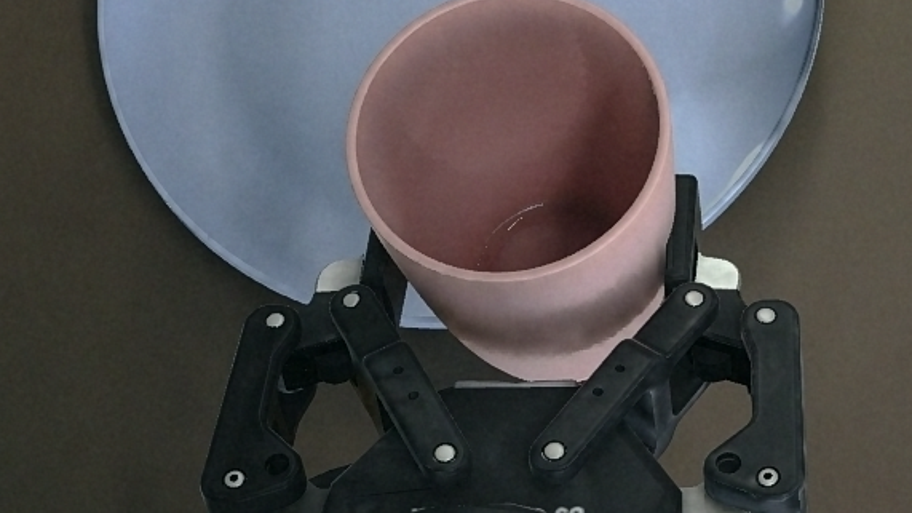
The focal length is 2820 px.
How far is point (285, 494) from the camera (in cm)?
65.8
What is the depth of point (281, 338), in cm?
68.7
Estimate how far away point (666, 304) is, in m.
0.685
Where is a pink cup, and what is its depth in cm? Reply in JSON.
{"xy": [566, 152], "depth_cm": 75.4}
